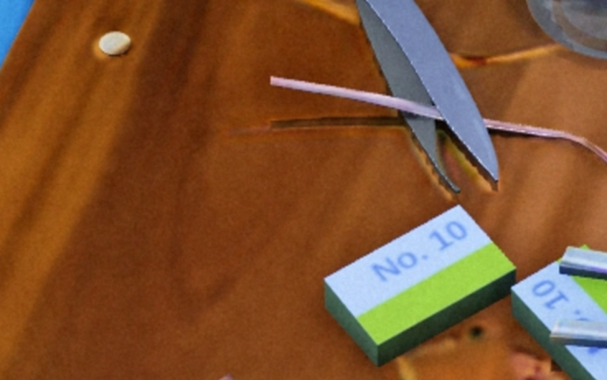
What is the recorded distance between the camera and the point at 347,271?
1309 millimetres

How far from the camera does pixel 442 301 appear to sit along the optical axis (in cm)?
130.0

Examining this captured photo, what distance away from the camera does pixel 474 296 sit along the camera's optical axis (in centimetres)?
130.5

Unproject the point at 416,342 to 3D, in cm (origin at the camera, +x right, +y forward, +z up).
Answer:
(3.5, 130.3, -4.8)

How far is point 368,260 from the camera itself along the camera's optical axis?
4.302ft

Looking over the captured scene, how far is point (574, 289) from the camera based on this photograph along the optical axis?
1.299 meters

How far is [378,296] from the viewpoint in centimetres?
130.2

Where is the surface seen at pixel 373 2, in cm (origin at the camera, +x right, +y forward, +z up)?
(2.4, 139.5, 6.3)

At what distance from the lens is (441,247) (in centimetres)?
131.4

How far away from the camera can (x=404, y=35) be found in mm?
1384

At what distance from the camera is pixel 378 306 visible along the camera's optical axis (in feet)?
4.265
